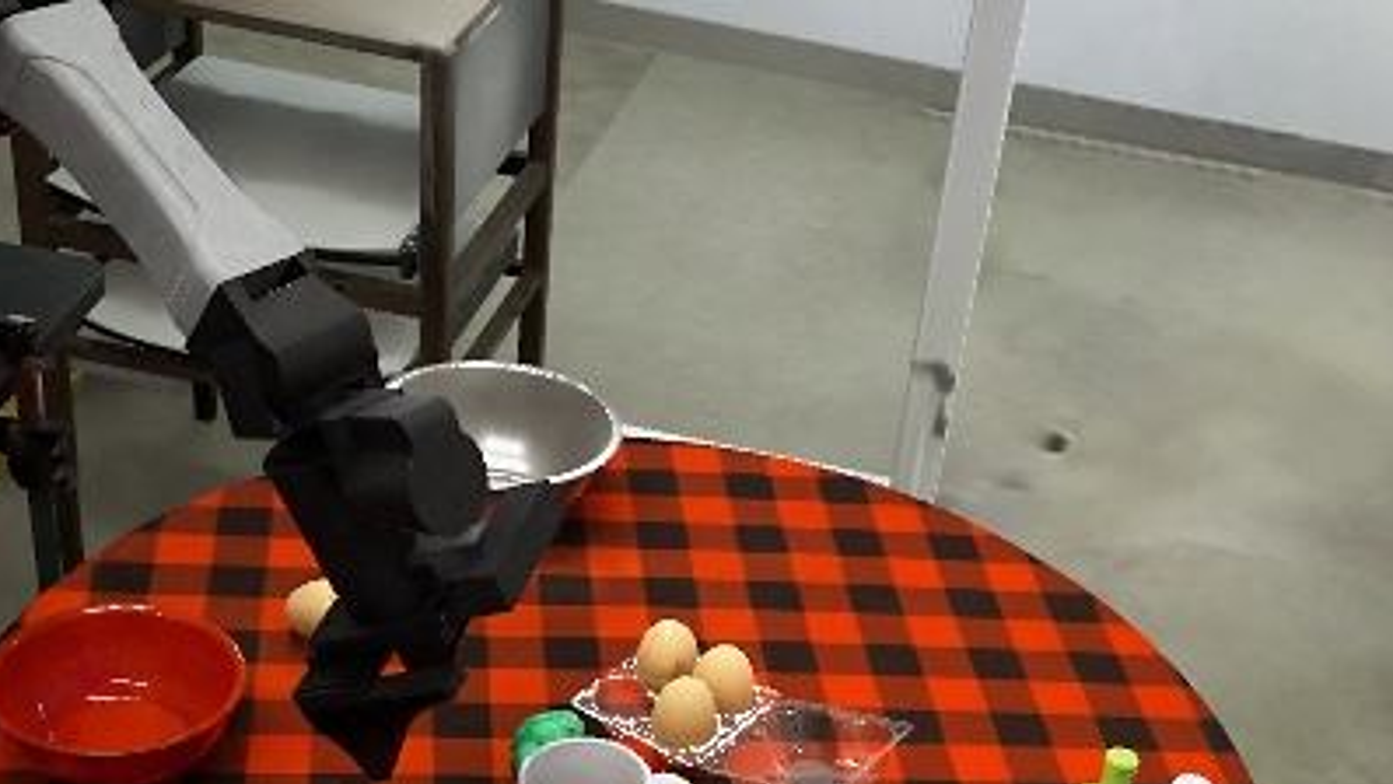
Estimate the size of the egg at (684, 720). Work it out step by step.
Real size ≈ 4.9 cm
Edge pixels: (684, 676), (684, 748)
Size in the image = 748 - 676 = 72 px
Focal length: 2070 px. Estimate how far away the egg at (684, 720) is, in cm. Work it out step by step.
Depth = focal length × real size / size in the image = 2070 × 4.9 / 72 = 140.9 cm
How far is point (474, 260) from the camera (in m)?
2.51
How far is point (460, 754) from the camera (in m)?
1.41
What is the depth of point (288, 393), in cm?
107.2
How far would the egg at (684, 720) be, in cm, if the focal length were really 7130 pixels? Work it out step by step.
Depth = focal length × real size / size in the image = 7130 × 4.9 / 72 = 485.2 cm
